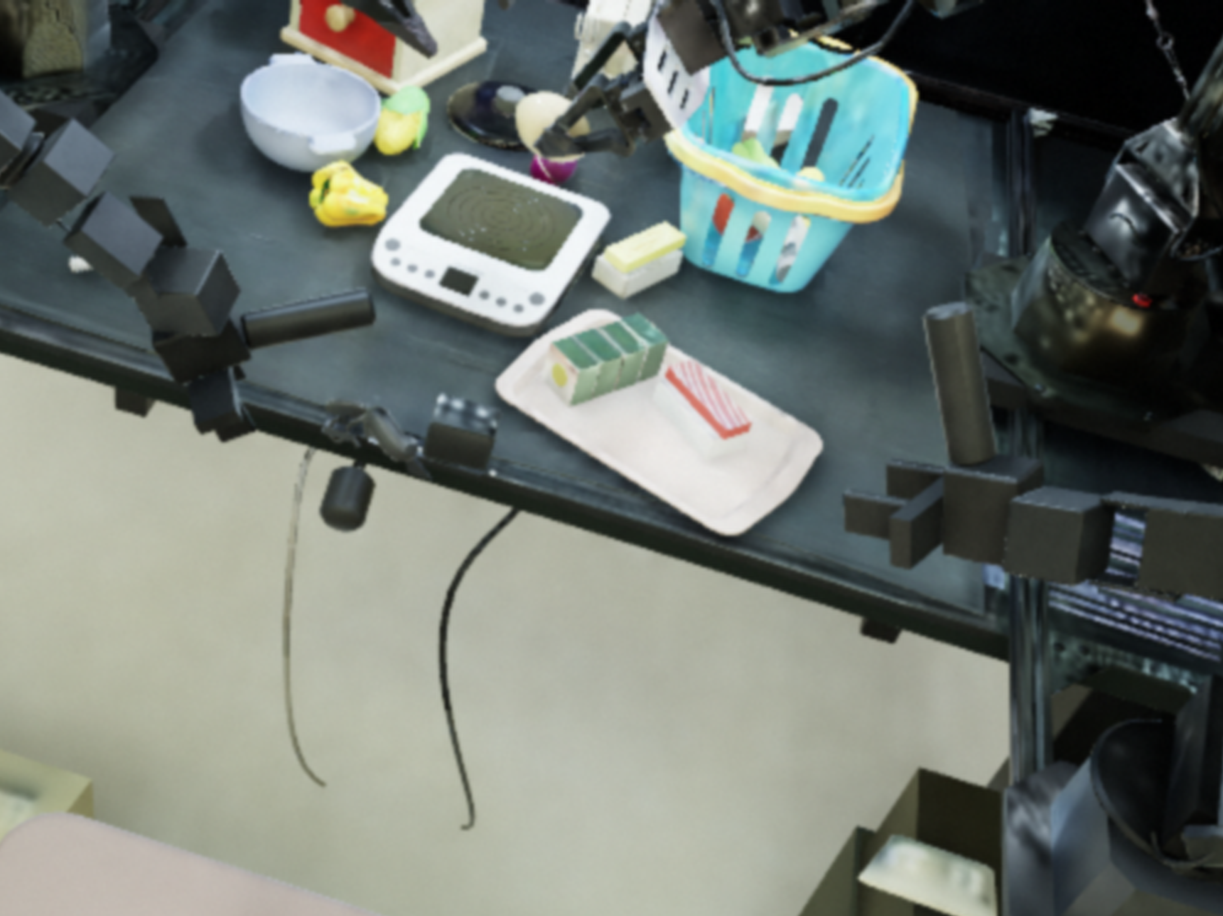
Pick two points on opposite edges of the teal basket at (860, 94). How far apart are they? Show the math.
Actual size ~ 17.6 cm
Edge pixels: (682, 174), (903, 174)
Apparent size = 903 - 682 = 221 px
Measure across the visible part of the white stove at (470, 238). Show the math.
Actual size ~ 15.9 cm
Edge pixels: (396, 211), (576, 278)
Apparent size = sqrt((576 - 396)**2 + (278 - 211)**2) = 192 px
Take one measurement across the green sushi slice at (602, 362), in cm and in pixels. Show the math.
Actual size ~ 5.0 cm
Edge pixels: (593, 329), (612, 392)
Apparent size = sqrt((612 - 593)**2 + (392 - 329)**2) = 66 px
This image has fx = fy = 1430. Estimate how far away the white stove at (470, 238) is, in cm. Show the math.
Distance = focal length * actual size / apparent size = 1430 * 15.9 / 192 = 118.4 cm
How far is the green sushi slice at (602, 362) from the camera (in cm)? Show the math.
Distance = focal length * actual size / apparent size = 1430 * 5.0 / 66 = 108.3 cm
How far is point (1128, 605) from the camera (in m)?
1.014
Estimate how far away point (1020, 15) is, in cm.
145.0
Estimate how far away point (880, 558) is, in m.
1.010
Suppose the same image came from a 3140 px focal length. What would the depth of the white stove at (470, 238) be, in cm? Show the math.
Distance = focal length * actual size / apparent size = 3140 * 15.9 / 192 = 260.0 cm
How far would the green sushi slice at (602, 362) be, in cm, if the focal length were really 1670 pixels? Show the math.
Distance = focal length * actual size / apparent size = 1670 * 5.0 / 66 = 126.5 cm
